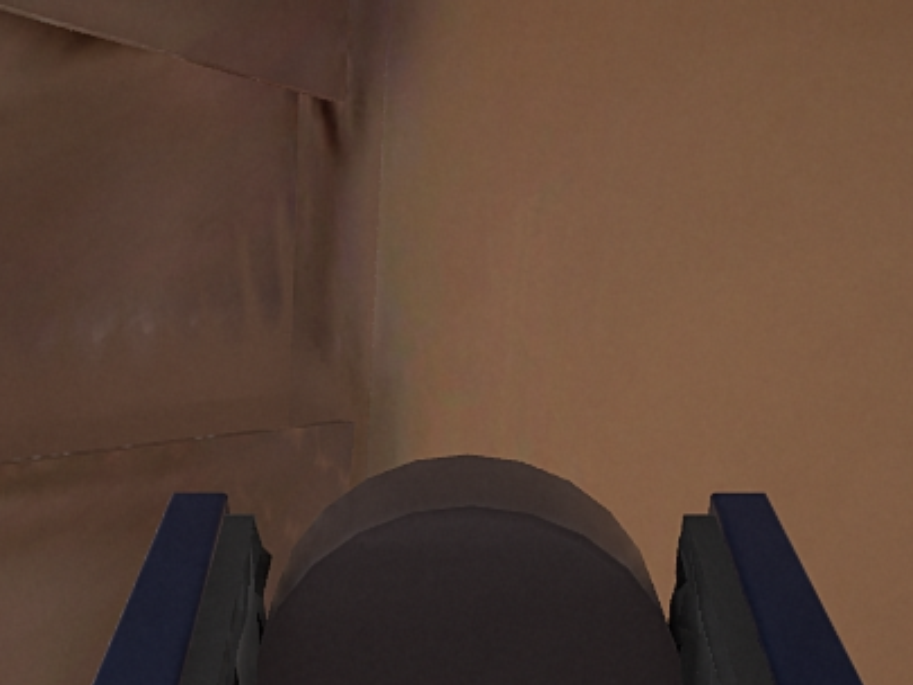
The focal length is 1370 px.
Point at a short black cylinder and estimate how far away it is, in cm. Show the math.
Location: (391, 668)
Edge pixels: (257, 660), (680, 660)
Span in pixels = 680 - 257 = 423 px
Physical span ≈ 2.7 cm
Depth = focal length · physical span / span in pixels = 1370 · 2.7 / 423 = 8.7 cm
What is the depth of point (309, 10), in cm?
35.4
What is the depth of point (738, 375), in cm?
36.3
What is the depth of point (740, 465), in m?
0.365
